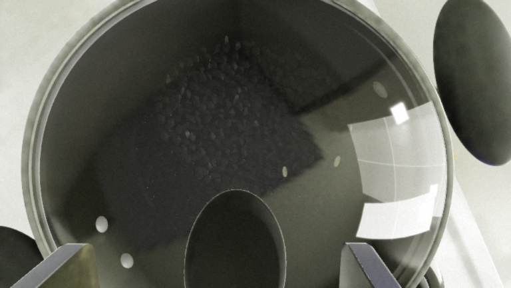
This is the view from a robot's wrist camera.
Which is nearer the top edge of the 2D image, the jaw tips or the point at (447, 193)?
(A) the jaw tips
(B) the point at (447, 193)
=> B
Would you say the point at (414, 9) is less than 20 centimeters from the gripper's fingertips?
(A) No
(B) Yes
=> A
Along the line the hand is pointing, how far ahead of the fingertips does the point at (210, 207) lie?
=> 1.1 centimeters.
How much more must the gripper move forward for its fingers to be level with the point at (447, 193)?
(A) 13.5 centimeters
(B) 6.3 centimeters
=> B
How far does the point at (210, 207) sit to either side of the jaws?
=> 0.5 centimeters left.
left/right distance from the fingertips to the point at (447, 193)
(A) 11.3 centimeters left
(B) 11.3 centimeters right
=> B
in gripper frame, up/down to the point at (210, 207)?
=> 1.2 centimeters up.
